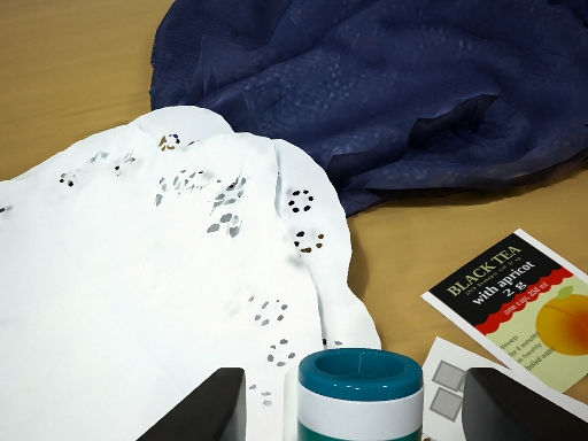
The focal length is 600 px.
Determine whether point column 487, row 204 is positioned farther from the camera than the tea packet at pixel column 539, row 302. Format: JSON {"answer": true}
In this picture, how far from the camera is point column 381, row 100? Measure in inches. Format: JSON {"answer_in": 11.4}
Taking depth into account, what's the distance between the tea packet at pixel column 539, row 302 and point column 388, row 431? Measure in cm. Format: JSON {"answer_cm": 17.0}
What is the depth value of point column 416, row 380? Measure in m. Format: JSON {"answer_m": 0.087}
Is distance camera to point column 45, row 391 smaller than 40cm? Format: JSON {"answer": true}
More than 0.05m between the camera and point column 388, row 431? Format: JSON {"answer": true}
